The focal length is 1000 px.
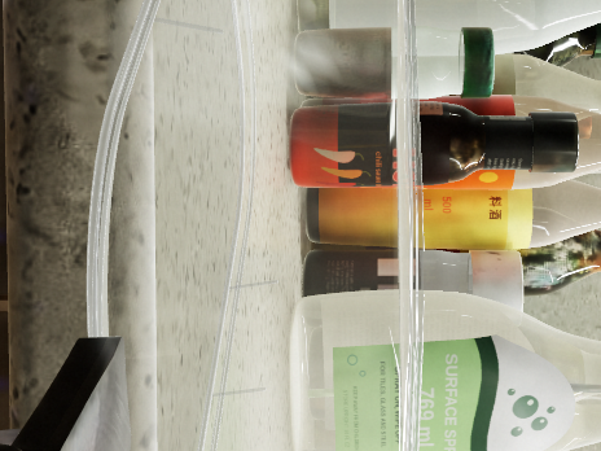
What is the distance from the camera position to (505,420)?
0.539 m

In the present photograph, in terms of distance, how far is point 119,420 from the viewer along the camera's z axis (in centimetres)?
16.4

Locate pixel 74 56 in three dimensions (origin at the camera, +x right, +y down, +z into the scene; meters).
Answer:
(-0.048, -0.036, 0.213)

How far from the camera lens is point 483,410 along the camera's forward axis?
536mm

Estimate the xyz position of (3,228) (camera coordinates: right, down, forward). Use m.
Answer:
(-0.074, 0.001, 0.256)

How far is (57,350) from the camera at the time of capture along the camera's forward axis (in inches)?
8.66

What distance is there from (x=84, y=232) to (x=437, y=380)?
0.344 m

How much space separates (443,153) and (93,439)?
39.8 centimetres

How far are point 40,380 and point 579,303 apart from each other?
660mm

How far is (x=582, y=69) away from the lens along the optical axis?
0.796 meters

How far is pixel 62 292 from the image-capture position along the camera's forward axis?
0.718 ft

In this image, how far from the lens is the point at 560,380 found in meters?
0.536

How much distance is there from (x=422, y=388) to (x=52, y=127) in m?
0.354

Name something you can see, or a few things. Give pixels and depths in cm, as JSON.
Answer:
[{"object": "small dark sauce bottle", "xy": [446, 127], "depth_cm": 52.7}]

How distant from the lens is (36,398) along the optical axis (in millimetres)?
222
